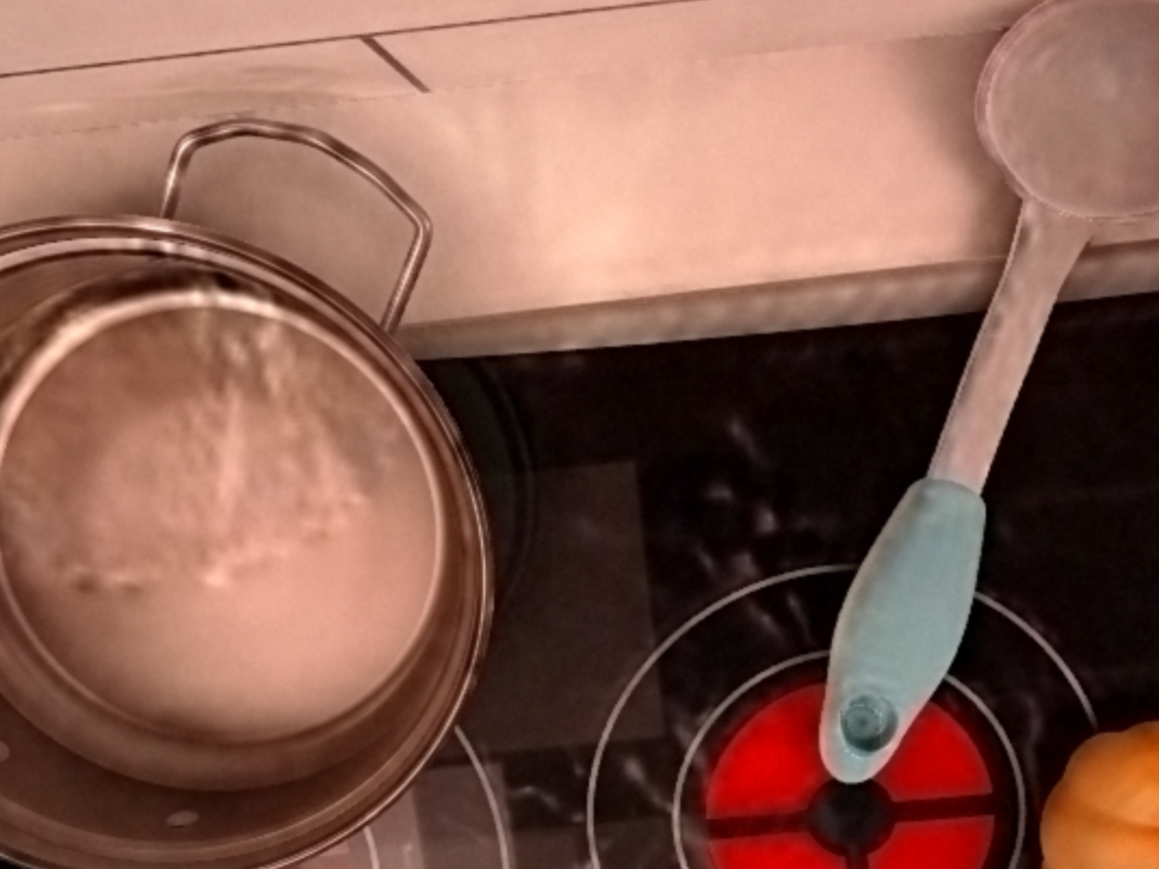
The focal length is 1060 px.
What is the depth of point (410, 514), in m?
0.175
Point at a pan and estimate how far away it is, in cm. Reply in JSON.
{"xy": [228, 499], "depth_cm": 17.5}
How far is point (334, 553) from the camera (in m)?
0.176
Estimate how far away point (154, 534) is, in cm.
17.6
